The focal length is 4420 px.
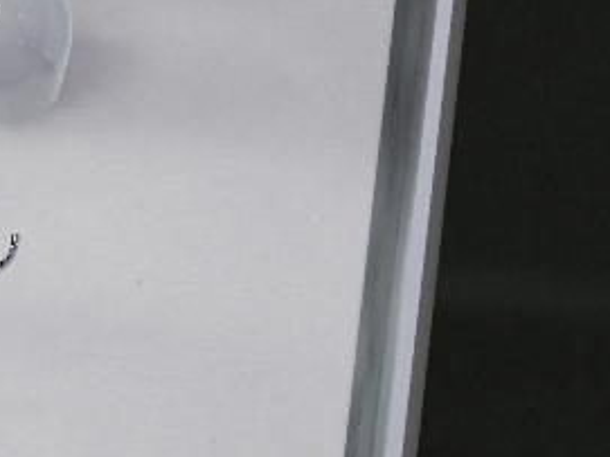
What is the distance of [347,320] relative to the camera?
8.231 feet

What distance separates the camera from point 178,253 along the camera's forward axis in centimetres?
253.0

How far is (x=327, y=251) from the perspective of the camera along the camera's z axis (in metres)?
2.53

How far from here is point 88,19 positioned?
2616 mm

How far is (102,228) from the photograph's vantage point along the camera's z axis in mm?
2537

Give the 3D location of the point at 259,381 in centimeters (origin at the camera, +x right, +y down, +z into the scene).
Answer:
(-2.5, 8.6, 248.6)

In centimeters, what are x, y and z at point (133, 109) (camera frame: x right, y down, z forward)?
(-10.0, -7.0, 258.3)

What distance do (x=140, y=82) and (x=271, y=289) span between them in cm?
16.1

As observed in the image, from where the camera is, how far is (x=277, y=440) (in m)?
2.46

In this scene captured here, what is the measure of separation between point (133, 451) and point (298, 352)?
0.370 feet

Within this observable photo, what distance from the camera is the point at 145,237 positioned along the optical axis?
2.54 metres

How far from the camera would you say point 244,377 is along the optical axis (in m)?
2.49

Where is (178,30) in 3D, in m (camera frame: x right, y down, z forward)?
(-0.074, -0.117, 2.614)

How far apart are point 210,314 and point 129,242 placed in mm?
67

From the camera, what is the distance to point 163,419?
2.47 metres
